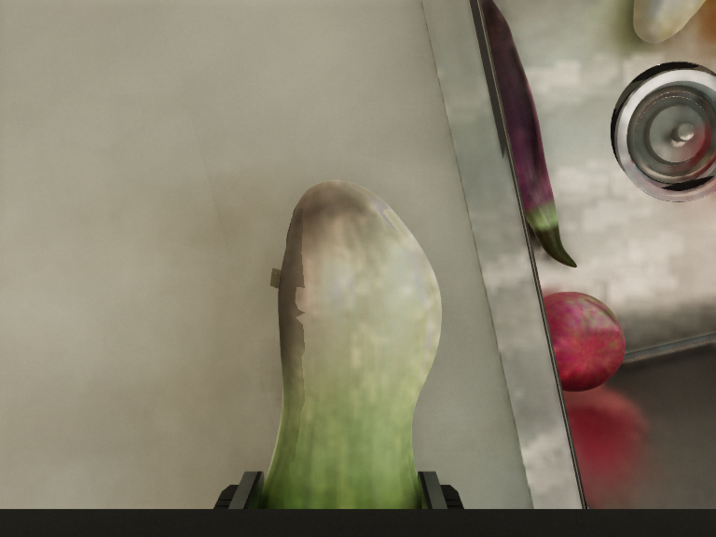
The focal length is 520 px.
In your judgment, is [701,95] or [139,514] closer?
[139,514]

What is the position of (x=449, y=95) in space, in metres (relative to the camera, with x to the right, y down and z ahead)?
(0.042, -0.079, 0.239)

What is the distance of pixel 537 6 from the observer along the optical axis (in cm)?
42.6

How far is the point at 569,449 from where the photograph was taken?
0.256 m

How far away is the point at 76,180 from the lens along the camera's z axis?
0.804 feet

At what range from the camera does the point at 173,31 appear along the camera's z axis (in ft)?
0.782

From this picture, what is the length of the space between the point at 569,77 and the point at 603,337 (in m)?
0.214

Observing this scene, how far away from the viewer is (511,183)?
0.243m

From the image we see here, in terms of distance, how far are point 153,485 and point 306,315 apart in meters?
0.154

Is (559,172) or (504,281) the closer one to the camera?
(504,281)

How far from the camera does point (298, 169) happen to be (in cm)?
24.5

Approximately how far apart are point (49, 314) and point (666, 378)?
0.424 meters

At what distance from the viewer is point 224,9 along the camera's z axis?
23.7 cm

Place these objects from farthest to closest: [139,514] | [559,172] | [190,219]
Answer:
1. [559,172]
2. [190,219]
3. [139,514]

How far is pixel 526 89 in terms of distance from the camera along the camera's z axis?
1.304 ft

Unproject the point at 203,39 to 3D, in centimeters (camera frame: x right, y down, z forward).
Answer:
(-7.0, -10.4, 23.9)

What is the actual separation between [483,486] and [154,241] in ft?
0.655
